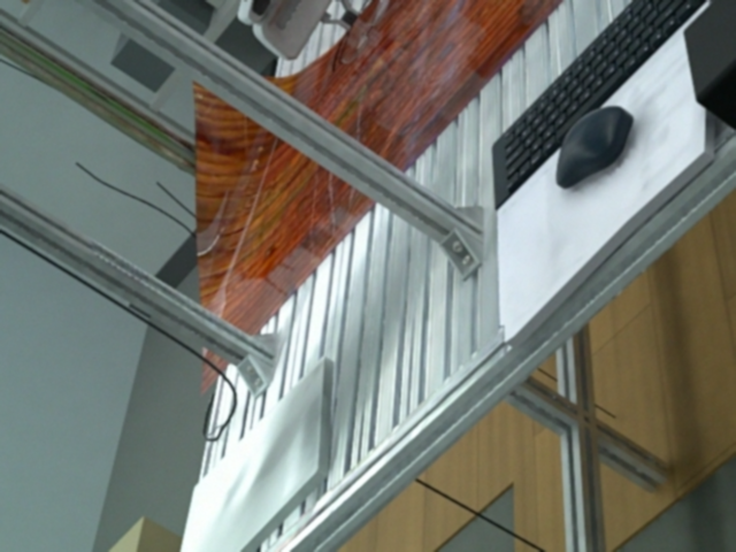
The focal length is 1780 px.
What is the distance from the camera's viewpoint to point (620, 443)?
2.702 meters

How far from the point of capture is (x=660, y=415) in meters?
2.822

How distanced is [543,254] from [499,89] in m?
0.426

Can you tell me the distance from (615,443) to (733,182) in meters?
1.232

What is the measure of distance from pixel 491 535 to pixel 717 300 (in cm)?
58.4

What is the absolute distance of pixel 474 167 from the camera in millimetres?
1935

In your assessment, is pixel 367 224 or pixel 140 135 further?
pixel 140 135

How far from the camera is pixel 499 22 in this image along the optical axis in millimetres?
2115

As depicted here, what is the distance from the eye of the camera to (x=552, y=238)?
5.343ft

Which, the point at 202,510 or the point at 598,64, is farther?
the point at 202,510

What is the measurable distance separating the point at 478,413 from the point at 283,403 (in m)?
0.388

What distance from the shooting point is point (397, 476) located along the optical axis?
1722mm

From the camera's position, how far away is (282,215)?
243.9cm

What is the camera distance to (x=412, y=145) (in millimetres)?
2140

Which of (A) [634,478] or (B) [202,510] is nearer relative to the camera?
(B) [202,510]

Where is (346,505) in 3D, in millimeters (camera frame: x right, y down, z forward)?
(-21, 225, 1749)

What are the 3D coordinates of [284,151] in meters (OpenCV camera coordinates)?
(-0.121, -0.181, 2.586)
